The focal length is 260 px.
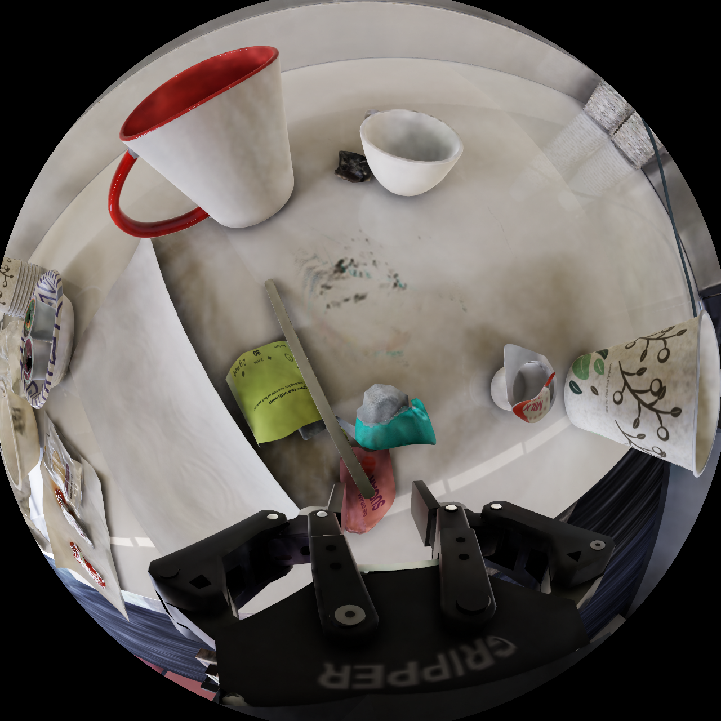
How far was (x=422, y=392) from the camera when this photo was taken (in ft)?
0.487

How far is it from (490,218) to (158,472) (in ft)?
1.052

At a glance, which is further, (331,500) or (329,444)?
(329,444)

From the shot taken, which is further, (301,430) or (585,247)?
(585,247)

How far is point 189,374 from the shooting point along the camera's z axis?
136 millimetres

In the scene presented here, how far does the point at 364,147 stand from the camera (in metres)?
0.115

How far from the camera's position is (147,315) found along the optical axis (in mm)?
144

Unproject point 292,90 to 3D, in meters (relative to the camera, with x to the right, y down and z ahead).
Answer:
(-0.079, -0.314, 0.170)

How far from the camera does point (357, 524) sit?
0.130 meters

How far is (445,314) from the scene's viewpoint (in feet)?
0.499

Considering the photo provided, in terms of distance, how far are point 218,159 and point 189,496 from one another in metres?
0.210

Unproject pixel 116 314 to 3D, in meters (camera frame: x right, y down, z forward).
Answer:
(-0.210, -0.039, 0.147)

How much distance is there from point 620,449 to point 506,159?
305 mm

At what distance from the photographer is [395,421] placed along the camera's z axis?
0.098 meters

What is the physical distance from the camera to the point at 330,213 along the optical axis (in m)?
0.156

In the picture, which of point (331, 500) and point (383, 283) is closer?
point (331, 500)

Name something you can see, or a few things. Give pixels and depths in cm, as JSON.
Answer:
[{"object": "single paper cup", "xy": [621, 391], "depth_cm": 9.0}, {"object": "small white cup", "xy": [415, 165], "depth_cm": 10.9}, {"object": "wooden stirrer", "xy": [312, 386], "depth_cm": 12.4}, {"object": "creamer cup", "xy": [520, 393], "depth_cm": 14.8}, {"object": "blank paper sheet", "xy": [168, 475], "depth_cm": 13.9}]

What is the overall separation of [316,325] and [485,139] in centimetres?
25.1
